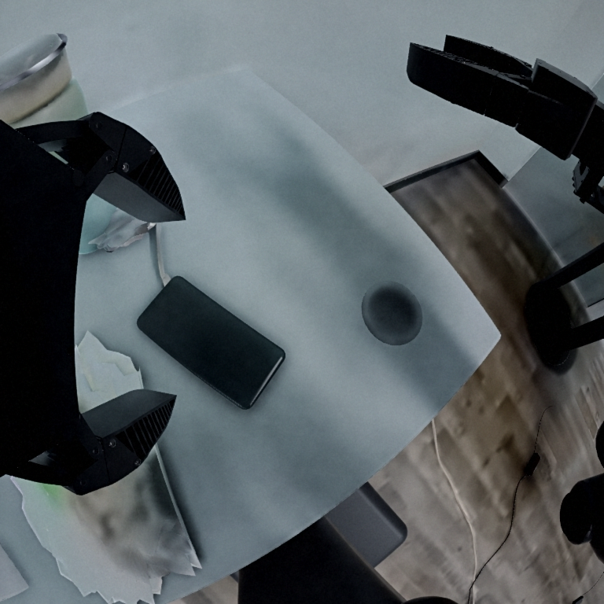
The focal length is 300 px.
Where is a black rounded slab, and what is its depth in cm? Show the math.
Location: (215, 333)
Opposite edges: (188, 371), (231, 312)
Size in pixels = sqrt((231 - 188)^2 + (371 - 312)^2) = 73 px
Actual size: about 6.4 cm
Depth = focal length * actual size / size in pixels = 300 * 6.4 / 73 = 26.3 cm
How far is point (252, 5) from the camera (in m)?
0.32
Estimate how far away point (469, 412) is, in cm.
106.4
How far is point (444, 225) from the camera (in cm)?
140.9
